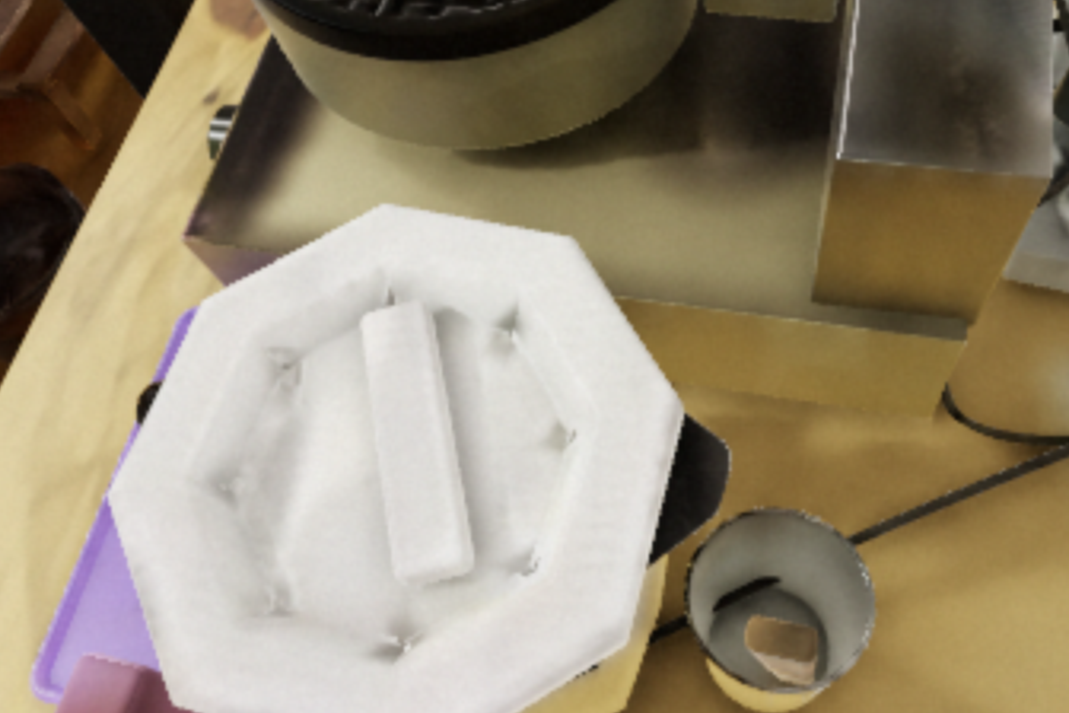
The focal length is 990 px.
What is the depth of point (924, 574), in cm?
41.2
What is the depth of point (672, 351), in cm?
41.8
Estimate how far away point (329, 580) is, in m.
0.234
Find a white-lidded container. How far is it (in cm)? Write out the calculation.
Position in the image: (412, 590)
Endpoints: (140, 396), (664, 566)
Span in the image = √((664 - 140)² + (566 - 396)²) = 551 px
Real span ≈ 13.8 cm
Depth = focal length · real span / span in the image = 990 · 13.8 / 551 = 24.8 cm
